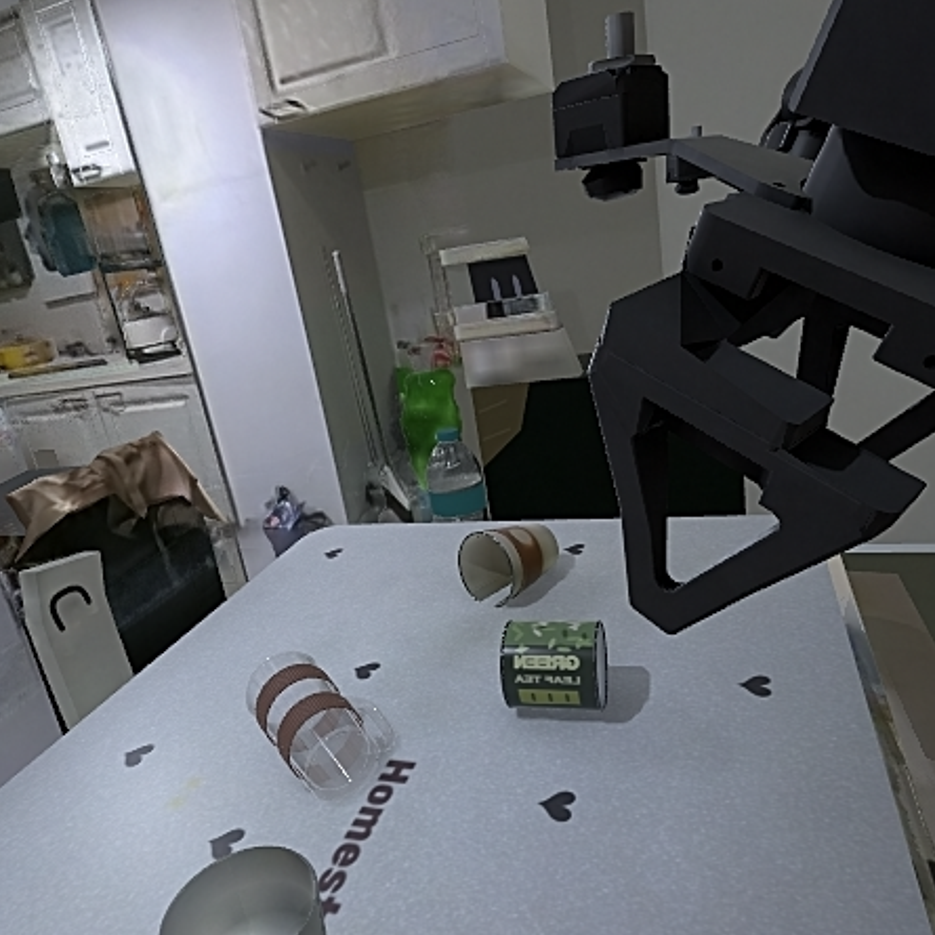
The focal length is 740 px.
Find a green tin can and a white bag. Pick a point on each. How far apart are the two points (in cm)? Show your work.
Green tin can: at (547, 669), depth ≈ 58.9 cm
White bag: at (70, 610), depth ≈ 132.3 cm
Gap in the image plane ≈ 73.8 cm
Depth gap = 132.3 − 58.9 = 73.4 cm
Straight-line distance = √(gap in the image plane² + depth gap²) = √(73.8² + 73.4²) = 104.1 cm
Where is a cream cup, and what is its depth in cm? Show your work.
Pixel: (526, 564)
Opposite edges: (460, 574), (558, 556)
Apparent span = √((558 − 460)² + (574 − 556)²) = 100 px
Actual span ≈ 11.6 cm
Distance = focal length × actual span ÷ apparent span = 740 × 11.6 ÷ 100 = 85.8 cm
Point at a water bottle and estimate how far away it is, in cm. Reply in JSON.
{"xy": [463, 494], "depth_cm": 205.3}
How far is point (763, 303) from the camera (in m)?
0.167
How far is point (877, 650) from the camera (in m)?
0.999
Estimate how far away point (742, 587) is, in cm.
17.0
